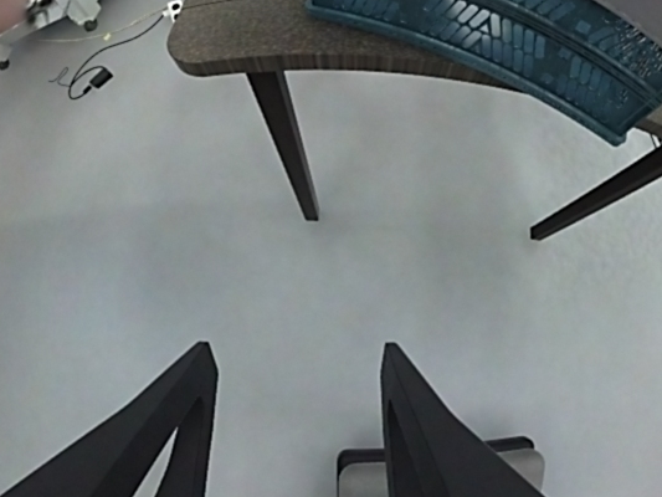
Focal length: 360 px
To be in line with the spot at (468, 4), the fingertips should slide 10.6 cm to the right.
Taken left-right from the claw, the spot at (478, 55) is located 12.7 cm to the right.
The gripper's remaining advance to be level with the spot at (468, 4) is 20.0 cm.
